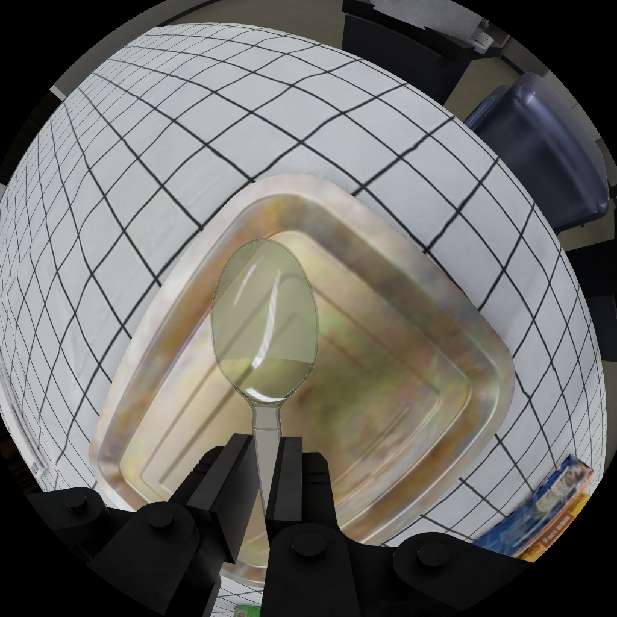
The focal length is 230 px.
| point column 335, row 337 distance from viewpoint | 105 mm |
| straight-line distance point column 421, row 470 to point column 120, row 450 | 192 mm |
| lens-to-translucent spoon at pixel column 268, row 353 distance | 68 mm |
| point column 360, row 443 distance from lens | 104 mm |
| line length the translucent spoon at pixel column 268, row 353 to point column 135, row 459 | 142 mm |
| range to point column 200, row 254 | 93 mm |
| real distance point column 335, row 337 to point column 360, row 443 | 57 mm |
